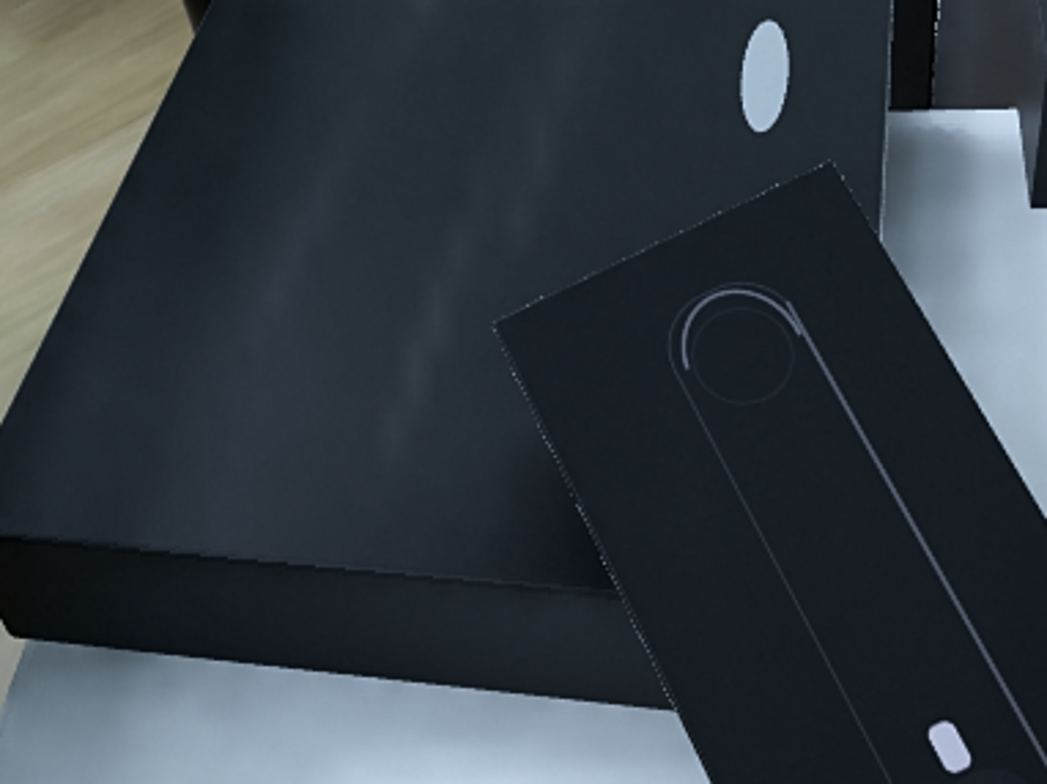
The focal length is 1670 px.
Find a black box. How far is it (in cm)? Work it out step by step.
Location: (864, 475)
Edge pixels: (669, 698), (1025, 485)
Size in the image = √((1025 - 669)² + (698 - 485)²) = 415 px
Real size ≈ 9.7 cm
Depth = focal length · real size / size in the image = 1670 · 9.7 / 415 = 39.0 cm
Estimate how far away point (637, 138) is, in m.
0.582
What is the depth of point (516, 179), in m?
0.577
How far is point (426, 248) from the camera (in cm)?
56.1
